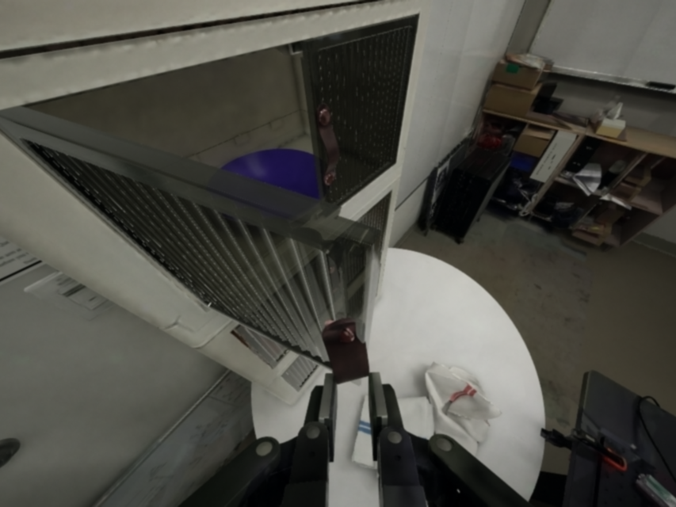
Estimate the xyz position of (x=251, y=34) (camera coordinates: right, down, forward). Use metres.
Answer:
(-0.057, -0.154, 0.174)

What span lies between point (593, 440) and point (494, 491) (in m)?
0.77

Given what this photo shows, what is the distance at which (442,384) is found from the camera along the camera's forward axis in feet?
2.09

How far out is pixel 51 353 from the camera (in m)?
0.48

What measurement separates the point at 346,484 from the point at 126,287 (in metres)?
0.70

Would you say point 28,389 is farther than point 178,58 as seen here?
Yes

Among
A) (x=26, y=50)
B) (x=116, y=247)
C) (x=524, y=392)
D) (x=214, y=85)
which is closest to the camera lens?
(x=26, y=50)

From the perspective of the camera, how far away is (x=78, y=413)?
1.908ft

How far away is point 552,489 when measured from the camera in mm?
608

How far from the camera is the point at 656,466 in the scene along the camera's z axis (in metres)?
0.48

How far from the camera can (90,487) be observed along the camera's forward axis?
0.72m

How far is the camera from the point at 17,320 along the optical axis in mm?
425

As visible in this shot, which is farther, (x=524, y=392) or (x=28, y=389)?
(x=524, y=392)

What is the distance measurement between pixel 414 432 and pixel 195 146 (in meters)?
0.81

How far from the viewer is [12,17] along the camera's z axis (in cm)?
11.1

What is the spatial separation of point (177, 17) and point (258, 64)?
0.39 m

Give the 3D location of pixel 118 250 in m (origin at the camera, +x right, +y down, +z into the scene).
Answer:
(-0.151, -0.002, 0.184)

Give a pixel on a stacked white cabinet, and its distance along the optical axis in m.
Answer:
(96,200), 0.163 m
